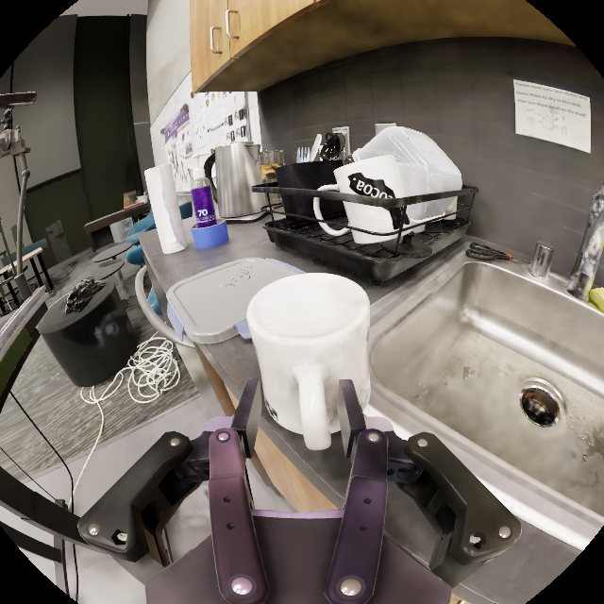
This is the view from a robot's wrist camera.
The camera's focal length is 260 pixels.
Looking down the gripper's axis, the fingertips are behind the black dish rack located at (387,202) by 158 mm.
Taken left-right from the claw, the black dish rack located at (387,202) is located 91 mm to the right.
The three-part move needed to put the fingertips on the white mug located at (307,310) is 4 mm to the right, 35 mm up and 32 mm forward.
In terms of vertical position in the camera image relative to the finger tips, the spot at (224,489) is further down.
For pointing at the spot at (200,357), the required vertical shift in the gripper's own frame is down.
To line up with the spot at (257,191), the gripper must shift left.
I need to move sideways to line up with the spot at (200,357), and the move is 166 mm to the left.
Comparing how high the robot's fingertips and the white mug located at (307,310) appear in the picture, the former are lower.
